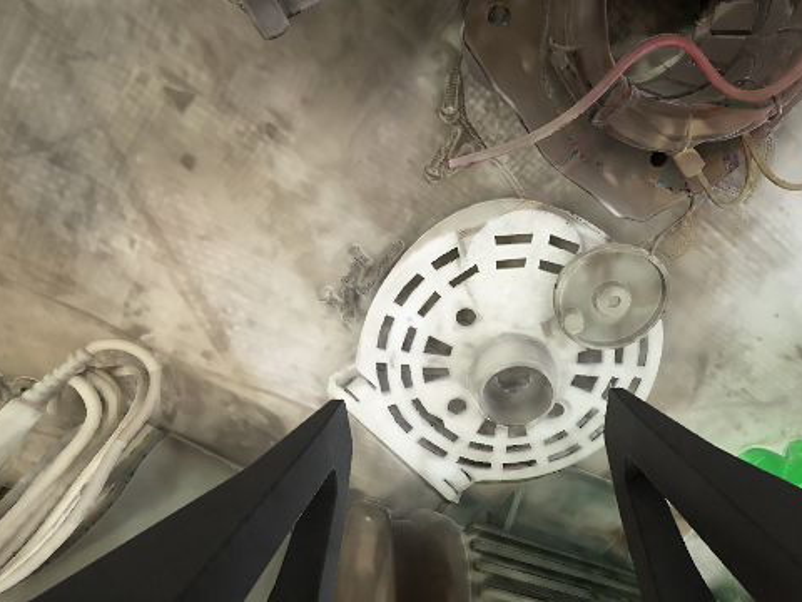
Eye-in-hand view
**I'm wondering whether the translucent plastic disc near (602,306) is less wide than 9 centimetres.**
Yep.

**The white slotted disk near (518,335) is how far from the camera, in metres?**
~0.211 metres.

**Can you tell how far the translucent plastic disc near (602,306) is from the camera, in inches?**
~7.8 inches.

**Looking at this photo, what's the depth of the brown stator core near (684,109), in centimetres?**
~12.6 centimetres.

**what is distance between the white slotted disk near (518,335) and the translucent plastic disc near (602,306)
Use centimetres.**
~3.5 centimetres.

